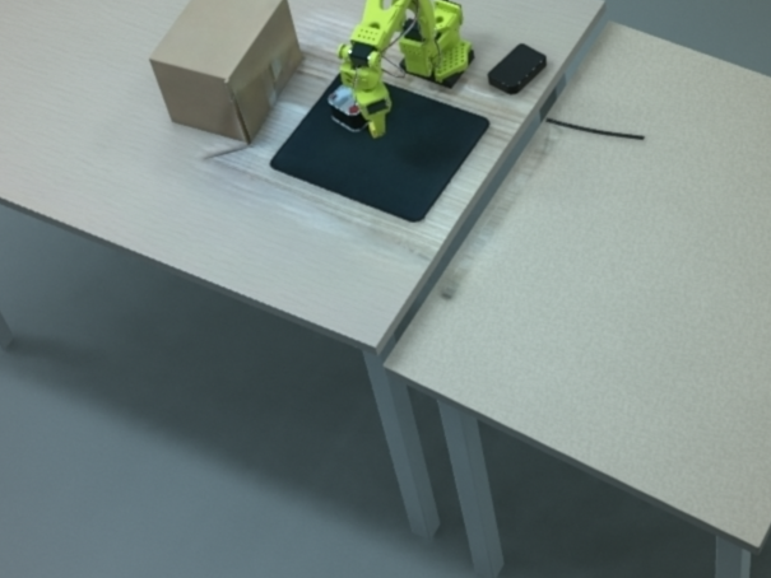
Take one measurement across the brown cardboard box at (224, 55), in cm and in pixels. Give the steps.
Real span ≈ 21.5 cm
Endpoints: (173, 24), (282, 91)
Apparent span = √((282 − 173)² + (91 − 24)²) = 128 px
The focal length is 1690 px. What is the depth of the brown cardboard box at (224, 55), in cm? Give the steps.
Distance from the camera = focal length × real span / apparent span = 1690 × 21.5 / 128 = 283.9 cm
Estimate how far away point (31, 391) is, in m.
3.463
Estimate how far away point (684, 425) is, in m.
2.390
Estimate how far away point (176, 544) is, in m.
3.198
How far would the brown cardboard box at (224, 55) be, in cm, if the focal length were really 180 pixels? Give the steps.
Distance from the camera = focal length × real span / apparent span = 180 × 21.5 / 128 = 30.2 cm
